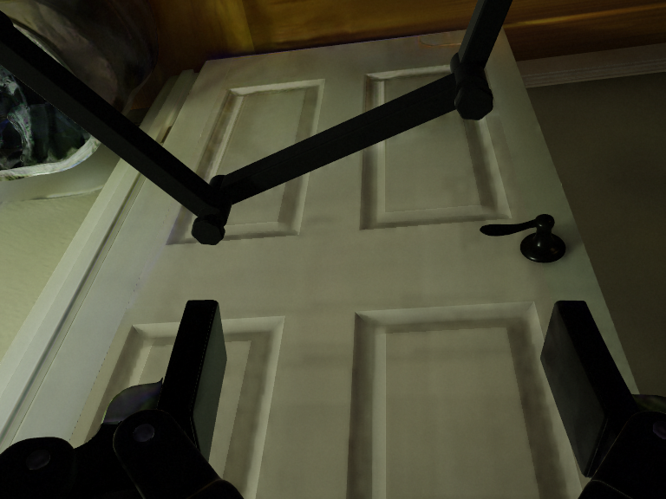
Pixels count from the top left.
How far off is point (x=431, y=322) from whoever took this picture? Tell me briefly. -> From where the picture was taken, point (x=431, y=322) is about 88.8 cm away.
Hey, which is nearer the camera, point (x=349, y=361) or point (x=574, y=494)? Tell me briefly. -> Of point (x=574, y=494) and point (x=349, y=361), the one nearer the lens is point (x=574, y=494).
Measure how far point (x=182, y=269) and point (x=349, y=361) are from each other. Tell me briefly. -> A straight line from point (x=182, y=269) to point (x=349, y=361) would be 36.3 cm long.
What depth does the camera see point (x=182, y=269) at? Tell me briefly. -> The camera is separated from point (x=182, y=269) by 104.7 cm.
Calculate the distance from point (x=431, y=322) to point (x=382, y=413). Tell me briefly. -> The real-world distance between point (x=431, y=322) and point (x=382, y=413) is approximately 16.8 cm.
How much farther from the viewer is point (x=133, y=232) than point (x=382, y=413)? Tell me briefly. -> The range offset of point (x=133, y=232) beyond point (x=382, y=413) is 37.2 cm.
